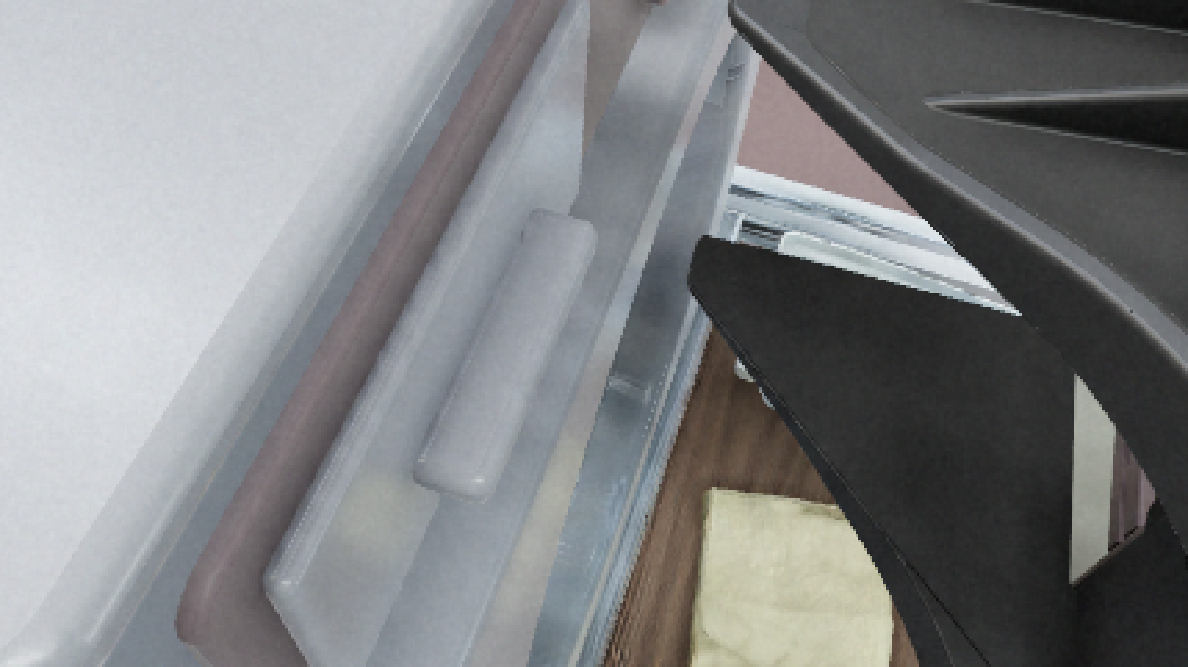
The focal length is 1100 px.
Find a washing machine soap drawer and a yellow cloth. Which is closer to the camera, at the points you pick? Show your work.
Washing machine soap drawer: pixel (463, 372), depth ≈ 15.9 cm
Yellow cloth: pixel (762, 565), depth ≈ 58.1 cm
Depths: 15.9 < 58.1
Answer: washing machine soap drawer
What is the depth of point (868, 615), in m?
0.565
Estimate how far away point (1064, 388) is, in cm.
21.4
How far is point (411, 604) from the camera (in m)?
0.184
